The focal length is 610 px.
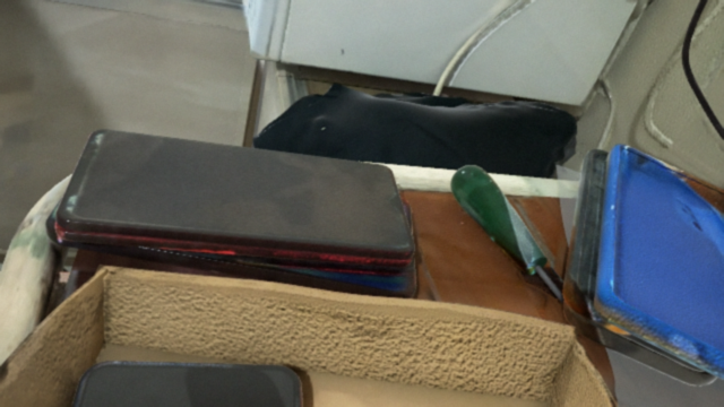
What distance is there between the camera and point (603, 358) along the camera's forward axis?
291mm

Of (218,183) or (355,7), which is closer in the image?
(218,183)

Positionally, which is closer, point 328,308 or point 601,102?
point 328,308

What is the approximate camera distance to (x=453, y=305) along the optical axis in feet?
0.796

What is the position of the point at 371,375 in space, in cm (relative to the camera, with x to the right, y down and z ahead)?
(0.4, 6.9, 24.5)

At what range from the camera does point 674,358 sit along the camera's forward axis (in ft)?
0.907

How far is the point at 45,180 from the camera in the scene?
104.7cm

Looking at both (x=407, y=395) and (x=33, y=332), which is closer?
(x=33, y=332)

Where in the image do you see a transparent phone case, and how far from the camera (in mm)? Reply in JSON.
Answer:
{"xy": [625, 347], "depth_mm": 285}

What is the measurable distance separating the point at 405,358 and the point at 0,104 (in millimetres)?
933

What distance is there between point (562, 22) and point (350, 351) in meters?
0.624

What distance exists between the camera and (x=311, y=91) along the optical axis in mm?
750

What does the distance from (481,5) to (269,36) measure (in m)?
0.246

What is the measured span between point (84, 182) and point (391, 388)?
158 millimetres

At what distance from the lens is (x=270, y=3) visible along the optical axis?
0.670m

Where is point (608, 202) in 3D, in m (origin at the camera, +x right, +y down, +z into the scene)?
(0.129, 0.000, 0.321)

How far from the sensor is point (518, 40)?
74.7 centimetres

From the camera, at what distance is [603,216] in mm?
316
